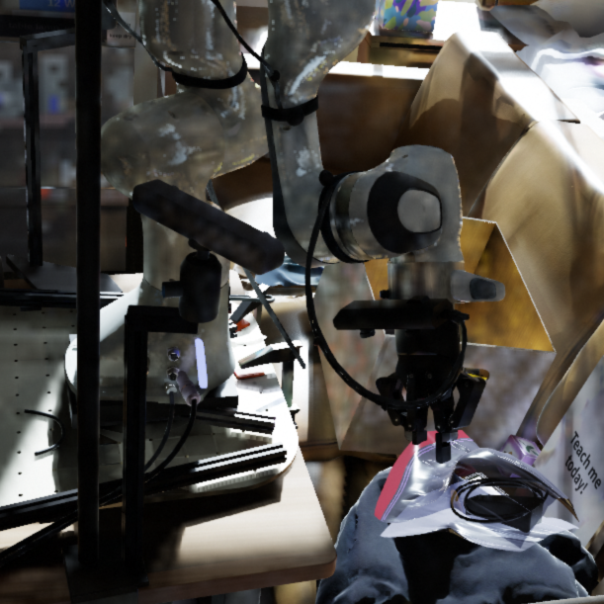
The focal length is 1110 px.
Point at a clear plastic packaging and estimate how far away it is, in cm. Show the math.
Position in the image: (411, 492)
Opposite edges: (386, 479), (569, 500)
Span in the image = sqrt((569 - 386)**2 + (500 - 479)**2) = 184 px
True span ~ 19.9 cm
Depth = focal length * true span / span in the image = 1110 * 19.9 / 184 = 120.0 cm
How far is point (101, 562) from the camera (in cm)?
123.7
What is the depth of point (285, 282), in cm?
235.7
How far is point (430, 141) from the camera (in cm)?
265.9
